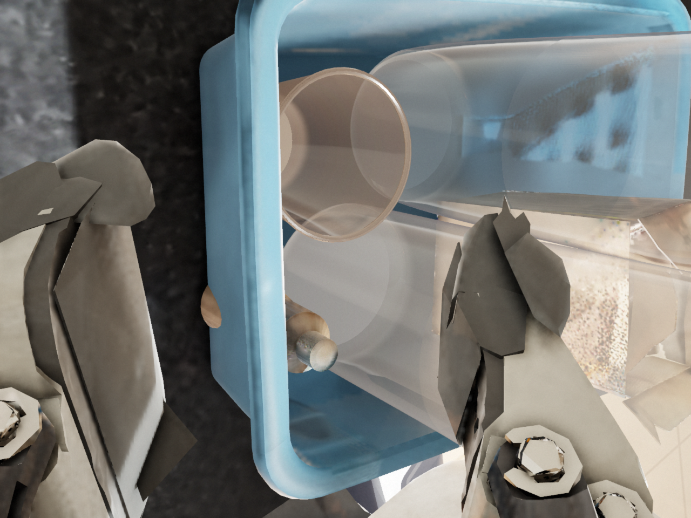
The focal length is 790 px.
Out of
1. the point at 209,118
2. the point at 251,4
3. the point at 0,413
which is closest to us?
the point at 0,413

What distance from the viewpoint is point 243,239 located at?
0.590 ft

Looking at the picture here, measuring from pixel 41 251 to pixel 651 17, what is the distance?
0.223m

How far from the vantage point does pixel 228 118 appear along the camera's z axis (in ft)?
0.687

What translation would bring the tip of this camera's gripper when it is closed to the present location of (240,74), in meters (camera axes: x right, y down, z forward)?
(-0.016, -0.038, 0.040)

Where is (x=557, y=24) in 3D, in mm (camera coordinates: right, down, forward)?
(67, -74, 247)

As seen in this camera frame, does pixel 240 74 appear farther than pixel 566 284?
Yes

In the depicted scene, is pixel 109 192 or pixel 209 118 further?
pixel 209 118

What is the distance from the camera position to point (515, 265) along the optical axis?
4.34 inches

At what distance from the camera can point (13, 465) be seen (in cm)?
7.5

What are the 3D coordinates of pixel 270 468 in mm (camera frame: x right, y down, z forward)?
(-18, 51, 191)

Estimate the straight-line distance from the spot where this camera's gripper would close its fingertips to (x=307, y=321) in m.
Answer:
0.083

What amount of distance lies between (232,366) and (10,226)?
14.3cm

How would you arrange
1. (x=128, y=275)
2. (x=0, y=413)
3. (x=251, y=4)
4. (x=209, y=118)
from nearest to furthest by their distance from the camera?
(x=0, y=413) < (x=128, y=275) < (x=251, y=4) < (x=209, y=118)

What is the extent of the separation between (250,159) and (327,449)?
0.277 feet

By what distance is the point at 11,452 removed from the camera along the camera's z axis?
0.245ft

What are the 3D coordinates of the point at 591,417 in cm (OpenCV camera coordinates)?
(3.1, 2.0, 9.9)

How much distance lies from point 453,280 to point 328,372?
0.152 meters

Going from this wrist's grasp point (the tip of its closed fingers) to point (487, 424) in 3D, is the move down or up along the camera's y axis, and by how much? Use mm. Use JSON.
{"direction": "down", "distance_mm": 23}

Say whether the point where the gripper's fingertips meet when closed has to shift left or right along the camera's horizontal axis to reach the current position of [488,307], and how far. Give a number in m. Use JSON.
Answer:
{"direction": "right", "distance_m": 0.027}

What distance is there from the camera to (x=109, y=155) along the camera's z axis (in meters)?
0.101

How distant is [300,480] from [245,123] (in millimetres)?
89

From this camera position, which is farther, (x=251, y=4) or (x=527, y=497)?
(x=251, y=4)

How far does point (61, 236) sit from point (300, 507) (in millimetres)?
880

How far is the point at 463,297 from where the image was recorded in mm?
112

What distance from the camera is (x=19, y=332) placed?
83 mm

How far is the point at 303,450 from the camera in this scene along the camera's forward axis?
0.210m
